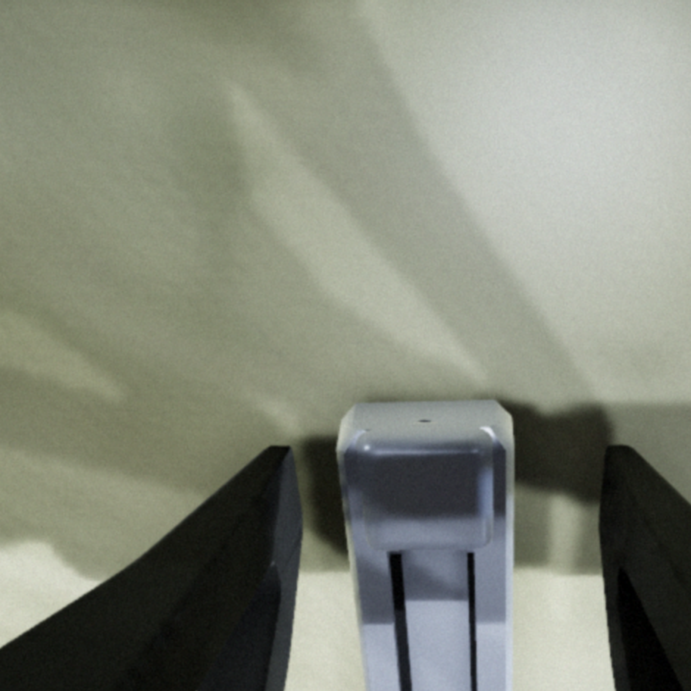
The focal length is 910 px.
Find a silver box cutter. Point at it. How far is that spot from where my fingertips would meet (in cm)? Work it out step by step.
Where the fingertips would meet: pixel (449, 482), depth ~ 11.7 cm
Silver box cutter: pixel (444, 635), depth ~ 12.8 cm
Ahead = object depth - fingertip depth = 12.8 - 11.7 = 1.1 cm
Right of the fingertips ~ -0.1 cm
Down from the fingertips ~ 2.3 cm
Total distance = sqrt(ahead**2 + right**2 + down**2) = sqrt(1.1**2 + (-0.1)**2 + 2.3**2) = 2.6 cm
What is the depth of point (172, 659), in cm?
7.2
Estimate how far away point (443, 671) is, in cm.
13.2
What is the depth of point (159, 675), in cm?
7.0
